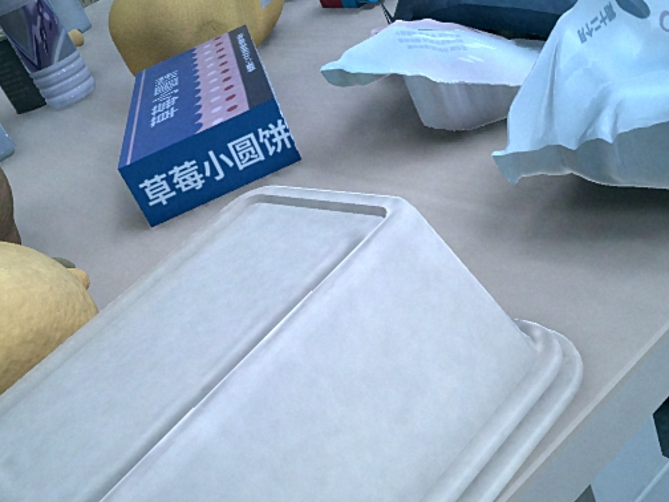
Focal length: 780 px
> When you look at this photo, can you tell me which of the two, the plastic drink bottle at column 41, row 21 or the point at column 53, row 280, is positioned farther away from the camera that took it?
the plastic drink bottle at column 41, row 21
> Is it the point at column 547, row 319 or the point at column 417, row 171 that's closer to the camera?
the point at column 547, row 319
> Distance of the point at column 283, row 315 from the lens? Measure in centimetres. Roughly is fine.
21 cm
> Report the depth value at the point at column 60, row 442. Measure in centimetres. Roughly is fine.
19 cm
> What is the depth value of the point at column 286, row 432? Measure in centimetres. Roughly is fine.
19 cm
